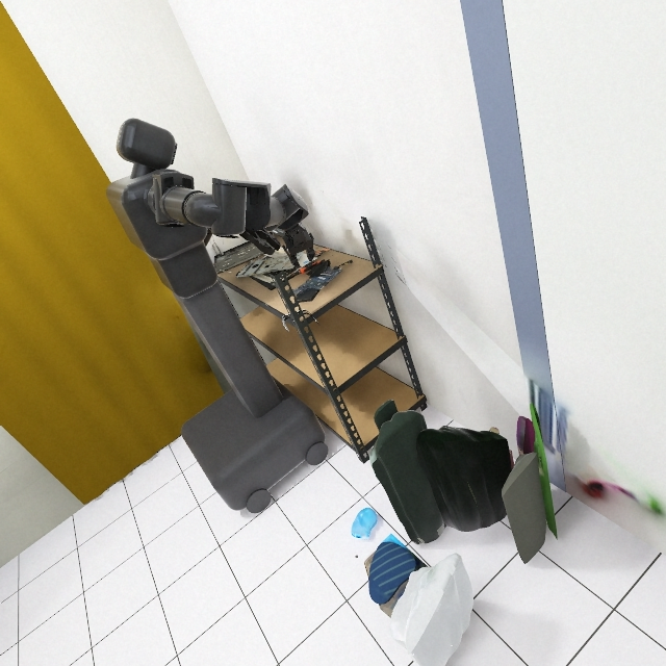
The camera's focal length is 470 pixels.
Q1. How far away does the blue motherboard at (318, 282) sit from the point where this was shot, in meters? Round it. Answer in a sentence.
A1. The distance between the camera and the blue motherboard at (318, 282) comes out to 1.6 m.

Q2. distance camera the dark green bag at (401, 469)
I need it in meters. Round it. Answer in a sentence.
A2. The z-distance from the camera to the dark green bag at (401, 469) is 1.3 m.

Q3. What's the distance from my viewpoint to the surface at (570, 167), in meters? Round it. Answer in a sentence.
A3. The distance from the camera to the surface at (570, 167) is 0.8 m.

